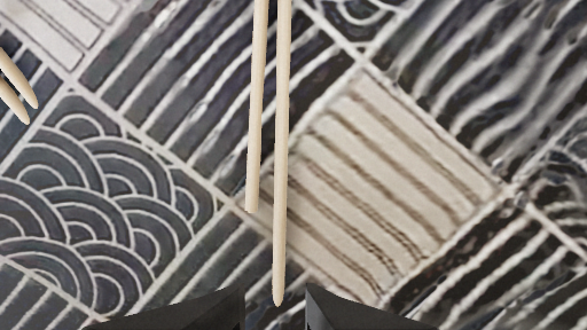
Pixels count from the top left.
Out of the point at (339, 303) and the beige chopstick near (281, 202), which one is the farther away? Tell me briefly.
The beige chopstick near (281, 202) is more distant.
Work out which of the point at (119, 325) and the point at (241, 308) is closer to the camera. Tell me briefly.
The point at (119, 325) is closest.
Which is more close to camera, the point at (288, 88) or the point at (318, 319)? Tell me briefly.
That would be the point at (318, 319).
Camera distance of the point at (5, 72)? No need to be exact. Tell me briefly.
Its depth is about 18 cm.
